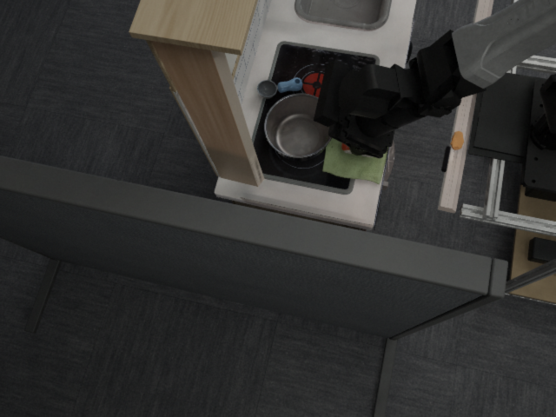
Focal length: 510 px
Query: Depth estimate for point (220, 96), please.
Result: 0.61 m
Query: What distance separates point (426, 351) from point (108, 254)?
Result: 0.88 m
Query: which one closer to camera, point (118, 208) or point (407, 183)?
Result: point (118, 208)
